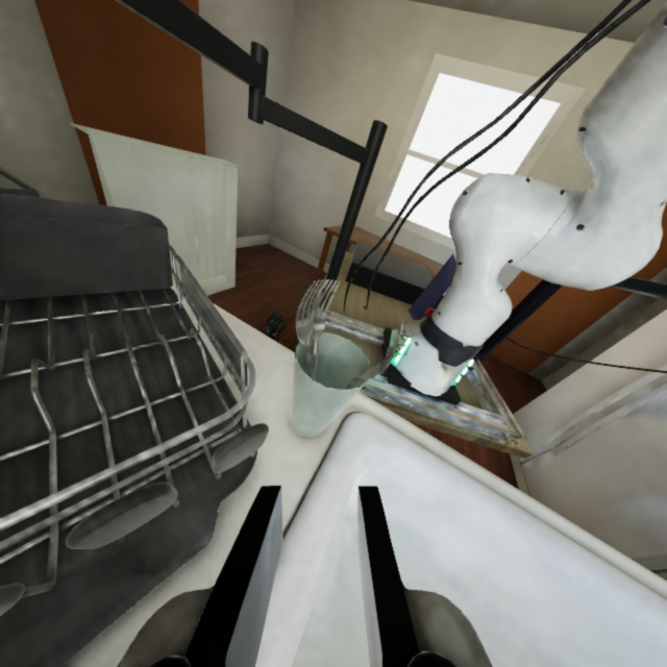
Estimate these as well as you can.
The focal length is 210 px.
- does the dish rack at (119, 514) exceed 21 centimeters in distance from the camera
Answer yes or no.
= no
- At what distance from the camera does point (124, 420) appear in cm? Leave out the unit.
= 22
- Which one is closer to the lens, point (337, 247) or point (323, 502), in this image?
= point (323, 502)
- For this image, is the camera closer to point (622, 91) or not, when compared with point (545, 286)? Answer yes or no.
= yes
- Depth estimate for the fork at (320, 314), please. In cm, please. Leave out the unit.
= 26
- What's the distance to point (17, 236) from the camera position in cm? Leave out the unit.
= 22
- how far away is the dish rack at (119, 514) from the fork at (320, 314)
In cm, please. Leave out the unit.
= 21
